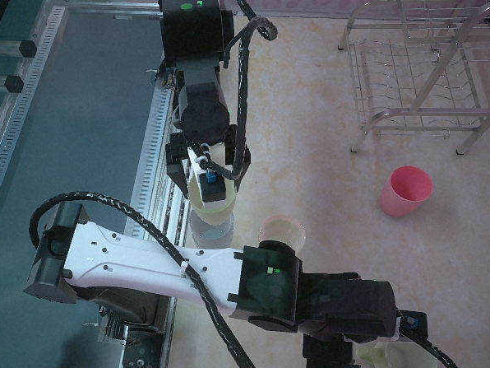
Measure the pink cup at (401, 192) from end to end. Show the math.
Actual size ≈ 11.3 cm
Opposite edges: (383, 211), (424, 170)
Size in the image = √((424 - 383)² + (211 - 170)²) = 58 px
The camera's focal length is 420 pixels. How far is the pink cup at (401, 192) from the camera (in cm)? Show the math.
Depth = focal length × actual size / size in the image = 420 × 11.3 / 58 = 81.8 cm
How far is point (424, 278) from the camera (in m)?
0.825
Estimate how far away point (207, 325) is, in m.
0.823
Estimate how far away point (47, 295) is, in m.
0.482
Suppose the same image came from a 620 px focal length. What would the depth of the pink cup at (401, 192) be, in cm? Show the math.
Depth = focal length × actual size / size in the image = 620 × 11.3 / 58 = 120.8 cm
